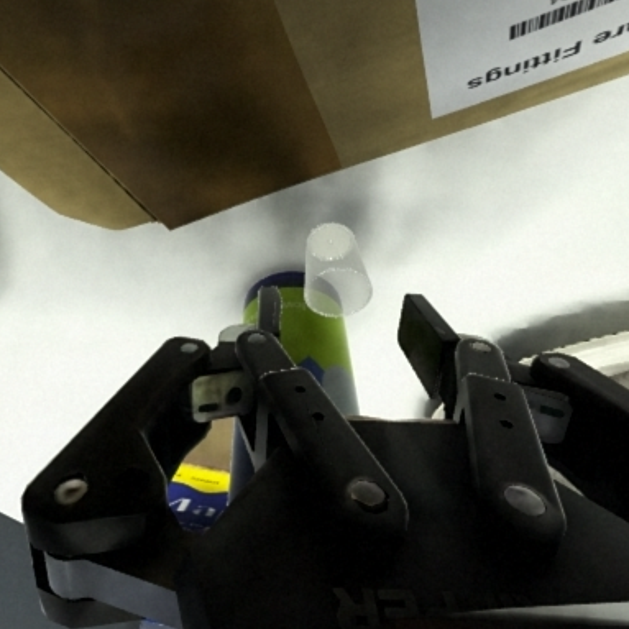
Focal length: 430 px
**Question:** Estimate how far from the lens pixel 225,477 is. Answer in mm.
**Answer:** around 266 mm

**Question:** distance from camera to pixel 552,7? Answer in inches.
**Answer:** around 3.5 in

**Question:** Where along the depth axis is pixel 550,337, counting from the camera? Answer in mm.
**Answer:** around 258 mm

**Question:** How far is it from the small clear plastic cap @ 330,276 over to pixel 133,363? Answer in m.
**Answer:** around 0.140 m

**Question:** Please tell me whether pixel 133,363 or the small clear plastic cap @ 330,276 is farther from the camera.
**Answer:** pixel 133,363

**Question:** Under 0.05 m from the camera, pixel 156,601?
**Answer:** no

